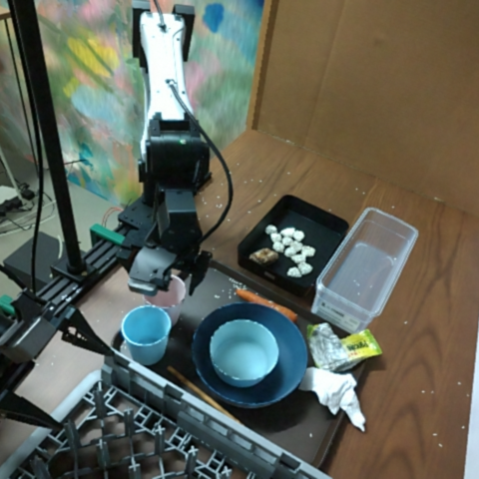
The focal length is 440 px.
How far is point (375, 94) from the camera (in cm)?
119.4
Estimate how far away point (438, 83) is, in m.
1.119
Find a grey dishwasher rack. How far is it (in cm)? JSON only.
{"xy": [236, 451], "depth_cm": 63.3}
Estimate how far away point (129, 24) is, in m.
1.506
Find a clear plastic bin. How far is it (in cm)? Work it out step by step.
Pixel: (356, 292)
Endpoints: (333, 255), (394, 286)
Apparent size = √((394 − 333)² + (286 − 255)²) = 68 px
Physical size ≈ 13.5 cm
Depth = focal length × physical size ÷ apparent size = 440 × 13.5 ÷ 68 = 87.4 cm
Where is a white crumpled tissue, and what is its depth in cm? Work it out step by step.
Pixel: (333, 395)
Endpoints: (330, 409), (349, 374)
Apparent size = √((349 − 330)² + (409 − 374)²) = 40 px
Physical size ≈ 7.2 cm
Depth = focal length × physical size ÷ apparent size = 440 × 7.2 ÷ 40 = 79.2 cm
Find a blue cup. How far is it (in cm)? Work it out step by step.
Pixel: (144, 321)
Endpoints: (140, 307), (157, 361)
Apparent size = √((157 − 140)² + (361 − 307)²) = 57 px
Physical size ≈ 9.8 cm
Depth = focal length × physical size ÷ apparent size = 440 × 9.8 ÷ 57 = 75.6 cm
